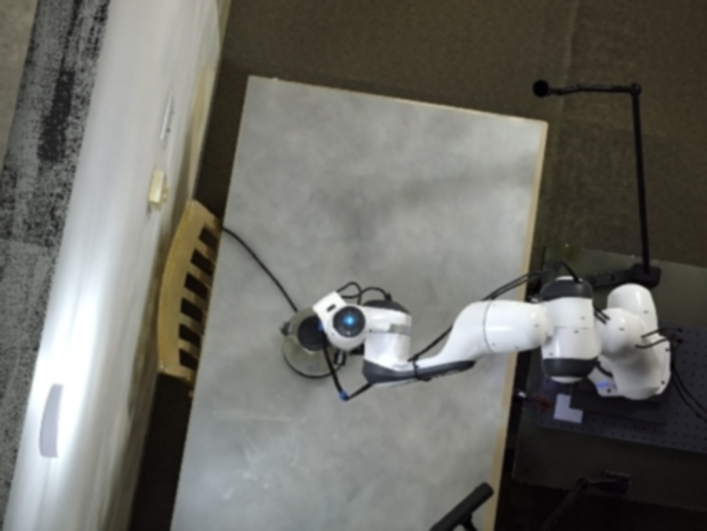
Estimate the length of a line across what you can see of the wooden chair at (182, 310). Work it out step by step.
True size ~ 41.5 cm
Edges: (171, 376), (200, 204)
Size in the image = sqrt((200 - 171)**2 + (376 - 204)**2) = 174 px
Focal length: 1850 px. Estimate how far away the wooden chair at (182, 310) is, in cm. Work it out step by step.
Depth = focal length * true size / size in the image = 1850 * 41.5 / 174 = 441.2 cm
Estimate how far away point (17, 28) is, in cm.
533.9
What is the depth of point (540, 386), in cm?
451.1
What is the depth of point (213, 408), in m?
4.441
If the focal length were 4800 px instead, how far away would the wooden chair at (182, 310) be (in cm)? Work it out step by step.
Depth = focal length * true size / size in the image = 4800 * 41.5 / 174 = 1144.8 cm
